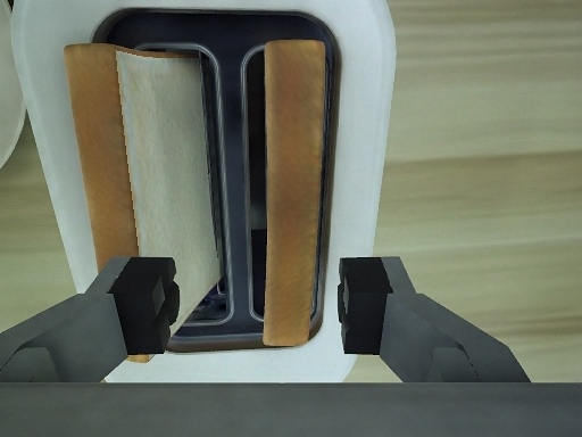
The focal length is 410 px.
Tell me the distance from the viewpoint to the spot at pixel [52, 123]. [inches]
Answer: Roughly 5.6 in from the viewpoint.
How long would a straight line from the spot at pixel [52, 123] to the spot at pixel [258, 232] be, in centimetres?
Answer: About 16.6 cm, straight-line.
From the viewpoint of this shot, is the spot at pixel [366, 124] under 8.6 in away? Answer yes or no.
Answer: yes
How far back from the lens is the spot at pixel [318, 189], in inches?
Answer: Around 5.2 in.
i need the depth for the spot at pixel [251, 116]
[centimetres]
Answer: It's about 26.7 cm away.
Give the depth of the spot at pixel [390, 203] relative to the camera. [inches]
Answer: 13.7 in or so.
